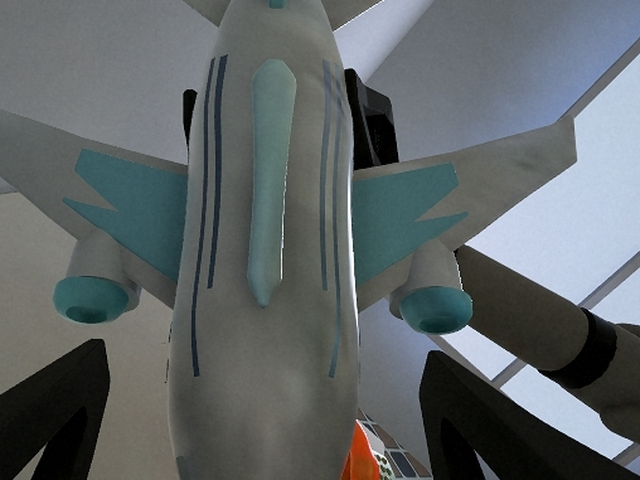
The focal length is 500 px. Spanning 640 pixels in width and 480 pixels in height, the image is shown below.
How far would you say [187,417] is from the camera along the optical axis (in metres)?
0.100

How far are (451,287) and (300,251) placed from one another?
5.6 centimetres

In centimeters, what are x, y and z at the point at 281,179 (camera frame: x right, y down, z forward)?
(-1.0, -1.5, 12.6)

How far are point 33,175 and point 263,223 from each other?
0.295 ft

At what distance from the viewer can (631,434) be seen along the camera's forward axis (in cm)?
39.7

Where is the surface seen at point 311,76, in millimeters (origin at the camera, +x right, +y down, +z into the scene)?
(-3, -52, 157)

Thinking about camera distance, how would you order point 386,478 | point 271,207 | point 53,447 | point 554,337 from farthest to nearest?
point 386,478
point 554,337
point 271,207
point 53,447

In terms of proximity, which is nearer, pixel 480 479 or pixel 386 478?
pixel 480 479

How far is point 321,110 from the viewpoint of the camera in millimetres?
149

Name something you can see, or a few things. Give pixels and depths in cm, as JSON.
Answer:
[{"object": "white toy airplane", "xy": [246, 256], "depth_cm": 11.4}]

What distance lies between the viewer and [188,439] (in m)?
0.100

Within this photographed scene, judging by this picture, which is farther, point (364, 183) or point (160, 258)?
point (364, 183)

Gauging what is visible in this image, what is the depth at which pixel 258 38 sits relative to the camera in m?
0.164

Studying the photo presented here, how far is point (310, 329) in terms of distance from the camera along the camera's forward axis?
0.108m

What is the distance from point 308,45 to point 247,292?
96 millimetres

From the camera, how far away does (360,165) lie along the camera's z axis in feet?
0.628

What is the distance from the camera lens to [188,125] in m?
0.171

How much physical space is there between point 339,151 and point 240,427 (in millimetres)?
83
